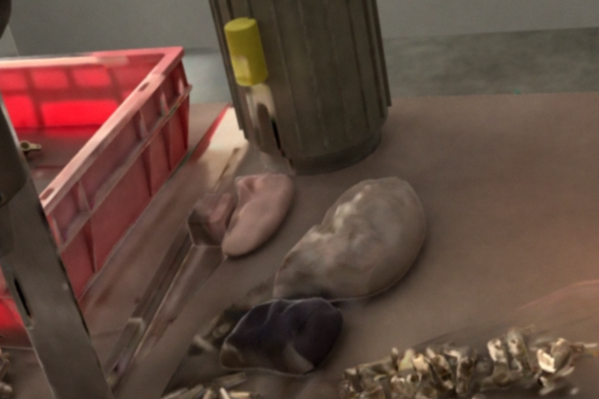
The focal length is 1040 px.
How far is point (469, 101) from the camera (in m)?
1.175
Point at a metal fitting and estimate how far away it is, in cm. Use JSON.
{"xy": [519, 333], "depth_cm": 80.2}
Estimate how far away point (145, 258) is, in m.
1.024
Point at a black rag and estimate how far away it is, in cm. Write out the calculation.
Pixel: (299, 351)
Edges: (234, 329), (338, 339)
Size in pixels = sqrt((338 - 234)**2 + (339 - 329)**2) = 104 px
Physical size ~ 8.7 cm
Depth = focal length * physical size / size in pixels = 1040 * 8.7 / 104 = 87.0 cm
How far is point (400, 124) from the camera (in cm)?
116.0
